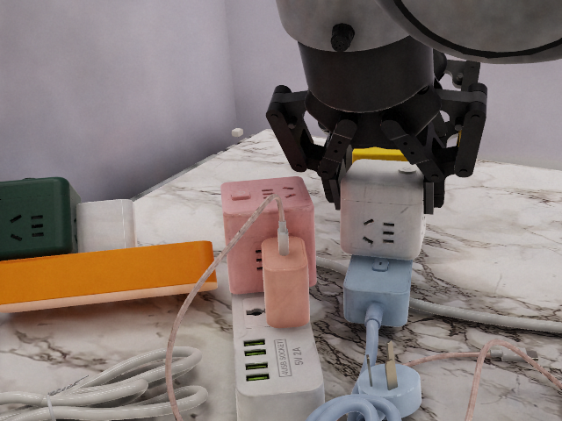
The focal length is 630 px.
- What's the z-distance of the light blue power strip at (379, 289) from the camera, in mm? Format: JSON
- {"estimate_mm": 413}
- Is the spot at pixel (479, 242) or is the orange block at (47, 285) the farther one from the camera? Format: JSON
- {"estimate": "spot at pixel (479, 242)"}
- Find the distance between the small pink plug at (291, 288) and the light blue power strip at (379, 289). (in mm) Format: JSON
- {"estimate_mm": 68}
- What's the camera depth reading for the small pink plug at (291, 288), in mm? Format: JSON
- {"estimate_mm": 379}
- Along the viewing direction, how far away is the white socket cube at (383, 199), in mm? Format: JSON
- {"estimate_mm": 436}
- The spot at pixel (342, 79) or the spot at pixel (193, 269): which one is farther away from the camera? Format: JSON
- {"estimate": "spot at pixel (193, 269)"}
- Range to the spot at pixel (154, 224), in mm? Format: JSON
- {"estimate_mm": 604}
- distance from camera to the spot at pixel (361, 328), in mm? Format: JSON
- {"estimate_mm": 441}
